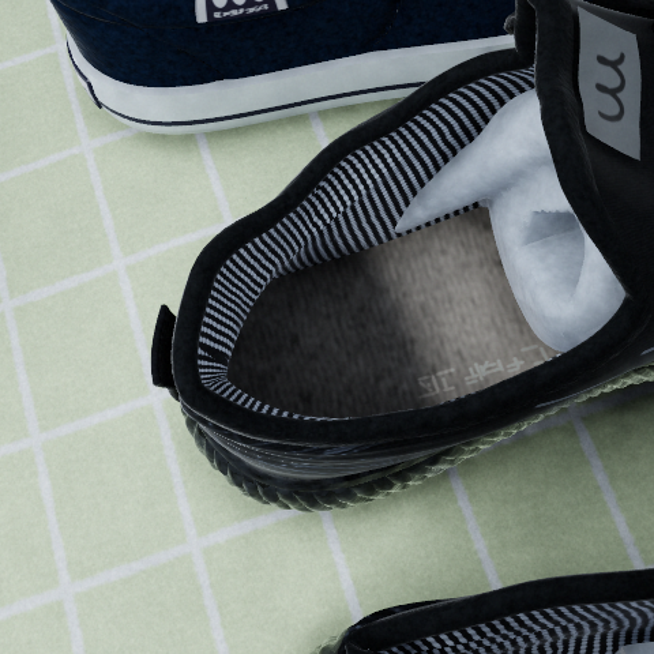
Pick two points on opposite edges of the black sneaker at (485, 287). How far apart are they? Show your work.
Actual size ≈ 8.1 cm
Endpoints: (423, 84), (528, 424)
Size in the image = √((528 - 423)² + (424 - 84)²) = 356 px
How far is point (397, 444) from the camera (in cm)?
18.4
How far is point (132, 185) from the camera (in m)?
0.284
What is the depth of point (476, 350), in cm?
22.5
